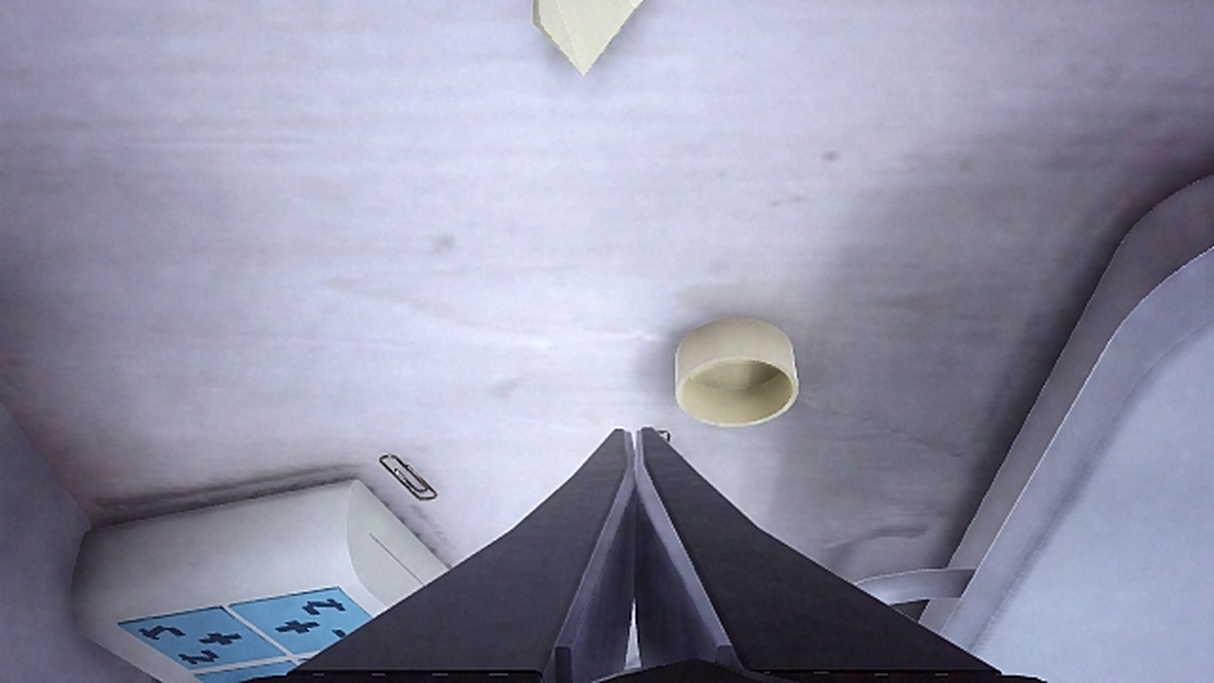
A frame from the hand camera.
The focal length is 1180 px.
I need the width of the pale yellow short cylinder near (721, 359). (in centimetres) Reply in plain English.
2.9 centimetres
